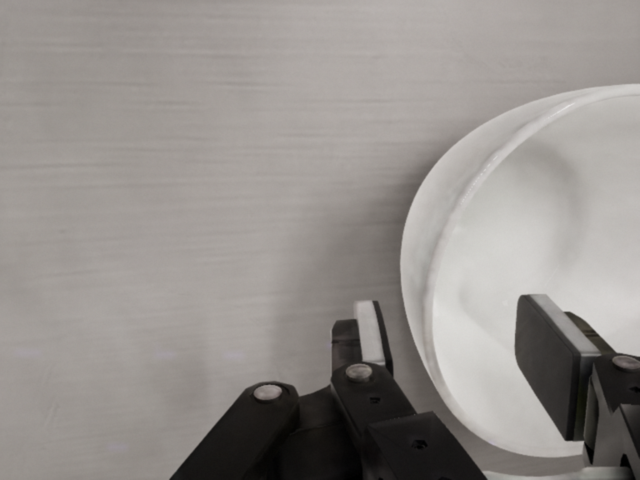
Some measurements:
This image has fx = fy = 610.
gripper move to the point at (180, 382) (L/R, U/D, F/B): 94 millimetres to the left, 60 millimetres down, 70 millimetres forward
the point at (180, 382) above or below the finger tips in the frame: below
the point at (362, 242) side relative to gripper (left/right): left
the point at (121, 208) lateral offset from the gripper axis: 109 millimetres to the left
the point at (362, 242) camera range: 257 millimetres
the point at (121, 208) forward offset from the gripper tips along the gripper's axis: 66 millimetres
